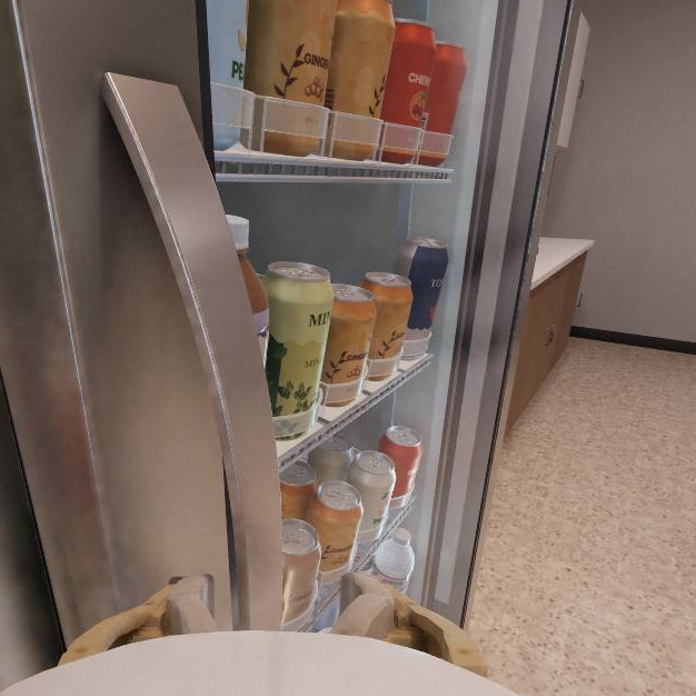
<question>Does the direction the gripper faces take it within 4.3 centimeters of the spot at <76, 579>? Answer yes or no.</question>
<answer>no</answer>
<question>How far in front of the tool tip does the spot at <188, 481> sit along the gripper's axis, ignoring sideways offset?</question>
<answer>roughly 0.9 centimeters</answer>
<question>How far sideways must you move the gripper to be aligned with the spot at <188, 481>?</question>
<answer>3.6 centimeters to the left</answer>
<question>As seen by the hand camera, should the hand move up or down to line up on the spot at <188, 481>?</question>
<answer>up</answer>
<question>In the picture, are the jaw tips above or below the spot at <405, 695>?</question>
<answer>above</answer>
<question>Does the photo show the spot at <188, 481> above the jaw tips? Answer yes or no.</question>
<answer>yes</answer>
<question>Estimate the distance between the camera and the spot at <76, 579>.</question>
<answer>roughly 20.0 centimeters</answer>
